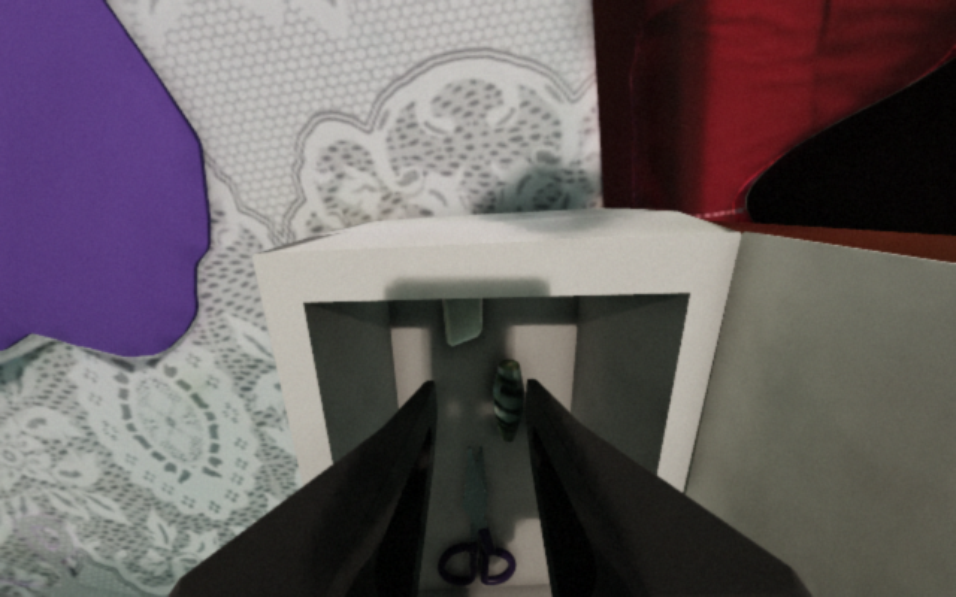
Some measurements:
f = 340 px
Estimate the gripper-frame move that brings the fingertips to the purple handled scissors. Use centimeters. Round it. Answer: 0 centimeters left, 14 centimeters down and 5 centimeters forward
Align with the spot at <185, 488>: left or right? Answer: left
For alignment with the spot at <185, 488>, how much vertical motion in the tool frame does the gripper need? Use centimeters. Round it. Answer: 13 centimeters down
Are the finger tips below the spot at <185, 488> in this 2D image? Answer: no
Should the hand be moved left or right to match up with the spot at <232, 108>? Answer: left
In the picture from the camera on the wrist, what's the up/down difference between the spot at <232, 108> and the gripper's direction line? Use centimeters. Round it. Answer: 9 centimeters up
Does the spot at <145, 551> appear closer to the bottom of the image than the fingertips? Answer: yes
